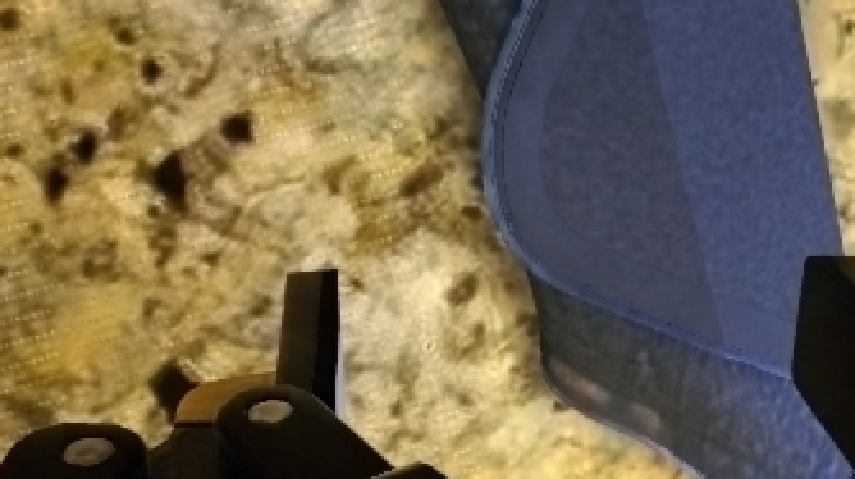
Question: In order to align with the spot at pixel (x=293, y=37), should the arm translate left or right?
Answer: Pretty sure it's left.

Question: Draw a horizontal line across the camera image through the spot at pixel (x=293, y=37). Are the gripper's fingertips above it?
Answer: No.

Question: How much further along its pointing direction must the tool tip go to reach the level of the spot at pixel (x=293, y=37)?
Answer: About 8.8 cm.

